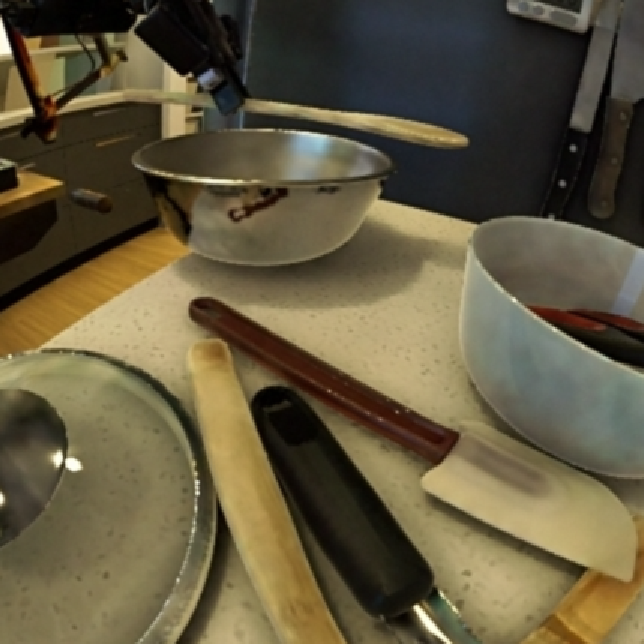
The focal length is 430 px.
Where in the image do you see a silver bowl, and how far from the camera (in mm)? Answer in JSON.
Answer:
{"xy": [328, 200], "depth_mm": 244}

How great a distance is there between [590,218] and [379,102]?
0.837ft

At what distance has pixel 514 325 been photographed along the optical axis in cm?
15.0

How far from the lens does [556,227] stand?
0.247 meters

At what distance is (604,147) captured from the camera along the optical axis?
12.36 inches

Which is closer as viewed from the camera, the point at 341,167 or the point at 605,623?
the point at 605,623

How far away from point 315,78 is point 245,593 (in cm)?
47.4

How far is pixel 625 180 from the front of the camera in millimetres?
332

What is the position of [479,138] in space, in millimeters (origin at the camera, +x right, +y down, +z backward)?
(156, -188, -384)

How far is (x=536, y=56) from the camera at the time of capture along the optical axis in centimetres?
31.7

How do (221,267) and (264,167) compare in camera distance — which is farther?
(264,167)

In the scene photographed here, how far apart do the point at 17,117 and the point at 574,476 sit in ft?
7.196

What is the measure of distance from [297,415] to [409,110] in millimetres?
362

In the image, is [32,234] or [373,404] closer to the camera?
[373,404]

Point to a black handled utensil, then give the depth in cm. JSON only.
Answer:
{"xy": [337, 505], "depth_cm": 12.4}

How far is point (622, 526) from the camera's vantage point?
0.122 meters

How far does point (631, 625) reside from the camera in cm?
9.6

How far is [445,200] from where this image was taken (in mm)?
433

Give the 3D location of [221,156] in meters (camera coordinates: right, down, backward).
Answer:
(-0.096, -0.151, -0.369)

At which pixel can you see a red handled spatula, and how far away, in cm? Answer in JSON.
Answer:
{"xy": [529, 506], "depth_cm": 13.3}

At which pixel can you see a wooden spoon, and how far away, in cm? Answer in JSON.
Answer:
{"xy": [428, 138], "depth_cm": 26.9}
